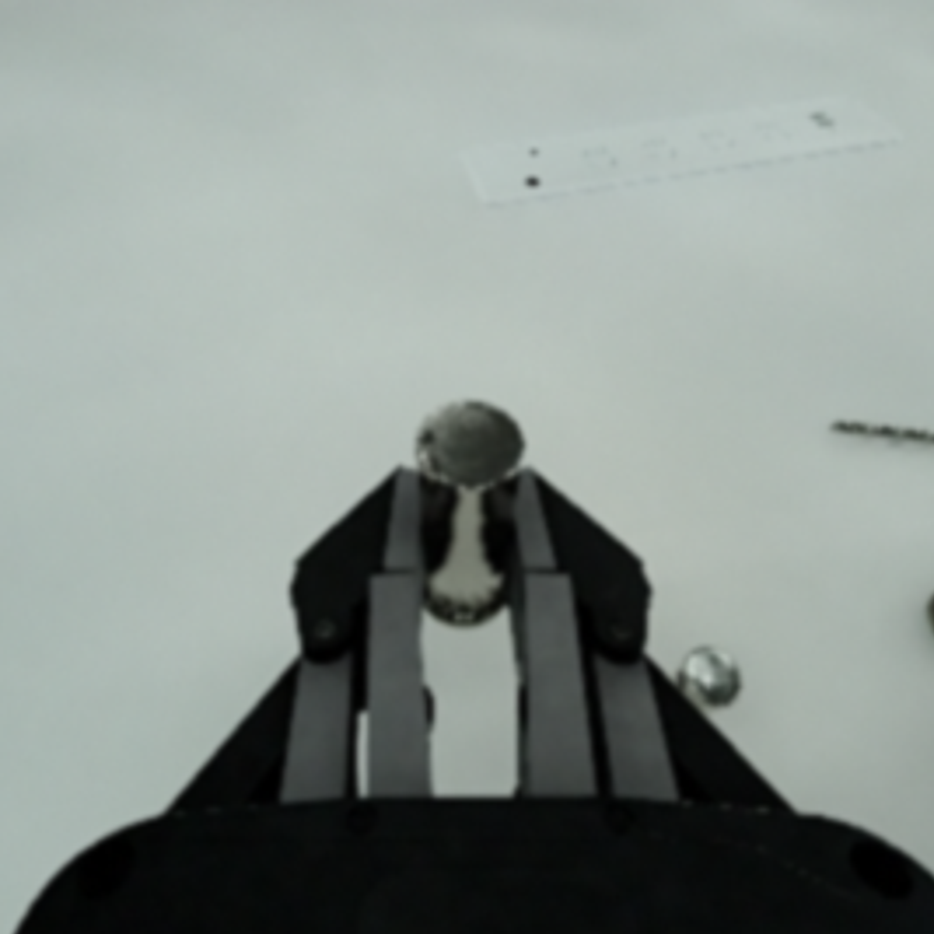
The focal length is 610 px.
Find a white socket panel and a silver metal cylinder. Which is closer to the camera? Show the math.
White socket panel: at (701, 138), depth ≈ 41.1 cm
Silver metal cylinder: at (467, 508), depth ≈ 11.0 cm
Comparison: 11.0 < 41.1
Closer to the camera: silver metal cylinder
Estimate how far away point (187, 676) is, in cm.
21.0
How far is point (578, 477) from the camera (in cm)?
25.7
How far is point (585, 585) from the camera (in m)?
0.108
